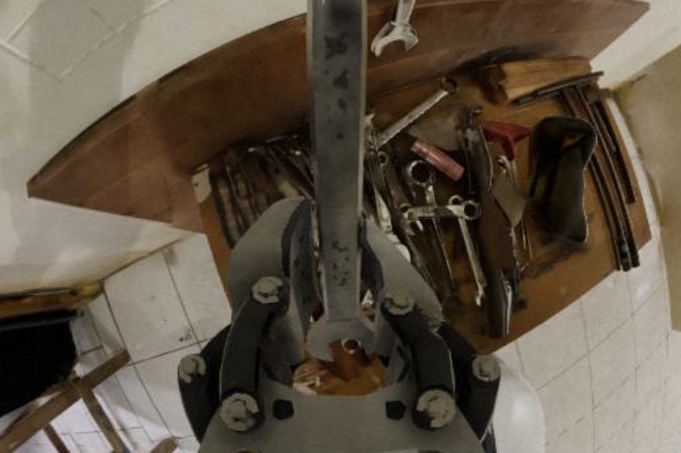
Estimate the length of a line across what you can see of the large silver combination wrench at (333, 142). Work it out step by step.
Actual span ~ 1.8 cm
Edge pixels: (311, 142), (364, 142)
Span in pixels = 364 - 311 = 53 px
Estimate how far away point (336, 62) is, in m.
0.080
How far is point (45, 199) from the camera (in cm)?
20.5
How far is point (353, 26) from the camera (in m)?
0.073
